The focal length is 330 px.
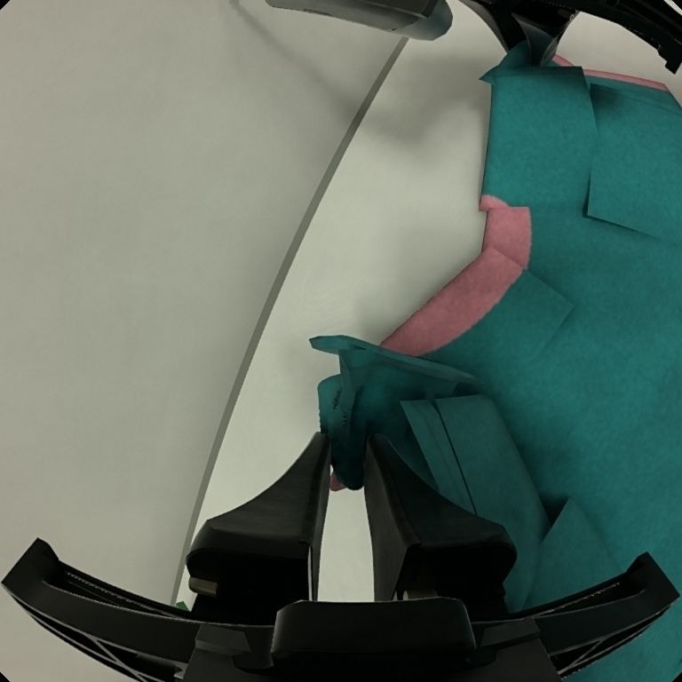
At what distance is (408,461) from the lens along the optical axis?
127mm

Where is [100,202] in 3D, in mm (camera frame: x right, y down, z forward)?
(-142, -82, 145)

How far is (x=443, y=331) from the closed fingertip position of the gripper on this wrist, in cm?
8.4

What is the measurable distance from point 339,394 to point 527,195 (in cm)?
14.6

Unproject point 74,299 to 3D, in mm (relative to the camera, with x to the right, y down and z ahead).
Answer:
(-165, -25, 154)

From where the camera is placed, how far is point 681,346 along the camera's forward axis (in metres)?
0.093

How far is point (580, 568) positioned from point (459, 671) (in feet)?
0.388

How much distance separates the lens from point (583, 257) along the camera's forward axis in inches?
5.05

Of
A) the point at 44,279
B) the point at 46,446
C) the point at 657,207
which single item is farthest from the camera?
the point at 46,446

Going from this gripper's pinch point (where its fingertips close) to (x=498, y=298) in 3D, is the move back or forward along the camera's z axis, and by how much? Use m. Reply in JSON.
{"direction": "forward", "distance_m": 0.030}

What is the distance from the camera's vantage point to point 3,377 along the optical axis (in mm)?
127

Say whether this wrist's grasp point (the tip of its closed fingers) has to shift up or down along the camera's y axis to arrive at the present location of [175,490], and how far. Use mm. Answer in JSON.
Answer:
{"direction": "down", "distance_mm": 103}

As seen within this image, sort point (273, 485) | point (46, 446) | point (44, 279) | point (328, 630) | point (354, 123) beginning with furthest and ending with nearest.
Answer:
1. point (354, 123)
2. point (46, 446)
3. point (44, 279)
4. point (273, 485)
5. point (328, 630)

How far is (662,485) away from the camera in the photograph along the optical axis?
87mm

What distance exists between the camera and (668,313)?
0.324 feet

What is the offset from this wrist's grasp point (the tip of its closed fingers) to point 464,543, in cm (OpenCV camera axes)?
(1.9, -0.6, -7.2)

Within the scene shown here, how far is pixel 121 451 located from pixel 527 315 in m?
0.294

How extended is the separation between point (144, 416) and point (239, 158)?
0.679 feet

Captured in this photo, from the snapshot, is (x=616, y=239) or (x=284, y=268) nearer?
(x=616, y=239)

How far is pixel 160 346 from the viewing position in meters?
0.213

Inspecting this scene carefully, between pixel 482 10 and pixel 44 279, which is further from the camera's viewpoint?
pixel 44 279

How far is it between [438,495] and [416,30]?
0.446 ft

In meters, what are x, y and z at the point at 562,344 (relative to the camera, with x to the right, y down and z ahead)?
(0.105, 0.001, 0.131)

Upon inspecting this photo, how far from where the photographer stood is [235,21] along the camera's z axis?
0.461 ft

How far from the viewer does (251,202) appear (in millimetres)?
223

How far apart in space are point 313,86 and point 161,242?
173 millimetres

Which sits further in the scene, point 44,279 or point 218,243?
point 218,243
